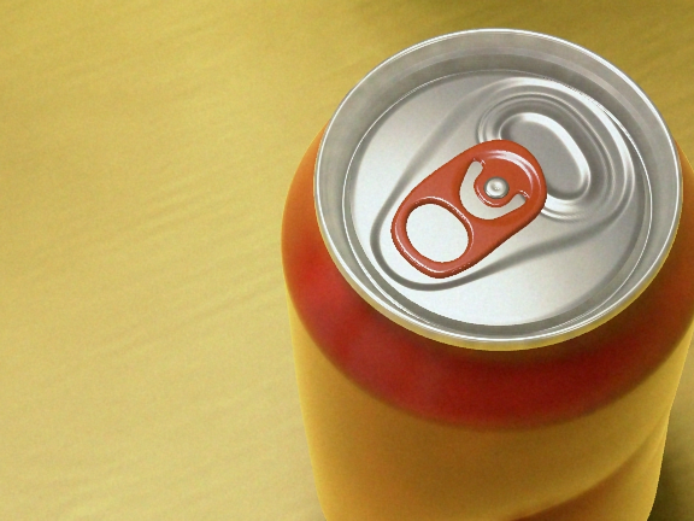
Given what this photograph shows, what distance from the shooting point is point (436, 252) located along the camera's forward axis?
0.30 m

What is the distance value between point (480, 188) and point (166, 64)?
0.523 feet

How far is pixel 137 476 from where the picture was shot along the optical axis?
1.338 ft

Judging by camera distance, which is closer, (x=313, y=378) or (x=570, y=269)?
(x=570, y=269)

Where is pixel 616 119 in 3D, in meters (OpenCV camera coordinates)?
(0.041, -0.021, 0.315)

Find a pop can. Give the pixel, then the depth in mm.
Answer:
(552, 227), 304 mm

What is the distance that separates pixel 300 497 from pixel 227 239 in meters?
0.06

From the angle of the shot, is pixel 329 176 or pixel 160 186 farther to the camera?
pixel 160 186

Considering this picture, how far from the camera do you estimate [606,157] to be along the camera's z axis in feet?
1.01

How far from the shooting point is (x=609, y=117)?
0.31 m

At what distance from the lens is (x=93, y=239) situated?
0.43 m

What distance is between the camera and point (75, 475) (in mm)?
409

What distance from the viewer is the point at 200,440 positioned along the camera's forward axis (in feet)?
1.35

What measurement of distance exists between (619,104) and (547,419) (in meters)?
0.05

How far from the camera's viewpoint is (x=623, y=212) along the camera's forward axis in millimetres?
304

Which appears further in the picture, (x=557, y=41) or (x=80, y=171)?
(x=80, y=171)

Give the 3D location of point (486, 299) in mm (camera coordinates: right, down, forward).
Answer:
(20, 6, 298)
